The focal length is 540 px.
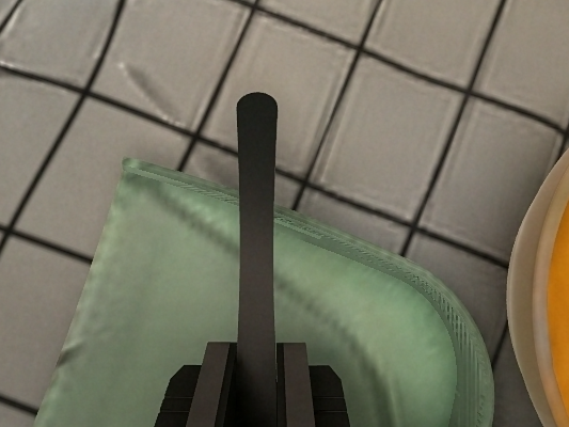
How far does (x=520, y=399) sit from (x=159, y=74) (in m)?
0.155

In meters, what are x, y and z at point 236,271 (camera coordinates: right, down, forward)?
(-0.015, 0.018, 0.168)

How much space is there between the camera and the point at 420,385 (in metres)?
0.165

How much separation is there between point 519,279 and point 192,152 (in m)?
0.104

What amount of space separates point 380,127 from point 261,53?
46 millimetres

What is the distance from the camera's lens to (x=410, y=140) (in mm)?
175

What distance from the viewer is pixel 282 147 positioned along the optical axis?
174 millimetres

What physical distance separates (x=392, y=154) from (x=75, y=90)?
10.6cm

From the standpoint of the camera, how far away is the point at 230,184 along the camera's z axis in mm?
173

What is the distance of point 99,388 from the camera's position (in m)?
0.164

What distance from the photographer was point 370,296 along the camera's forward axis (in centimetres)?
16.8

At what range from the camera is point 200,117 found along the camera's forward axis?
6.89 inches

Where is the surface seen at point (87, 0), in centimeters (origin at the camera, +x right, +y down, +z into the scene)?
(-6.6, -7.1, 17.9)

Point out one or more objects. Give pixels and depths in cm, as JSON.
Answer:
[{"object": "black spoon", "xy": [257, 146], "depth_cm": 12.6}]

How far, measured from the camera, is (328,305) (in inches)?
6.60
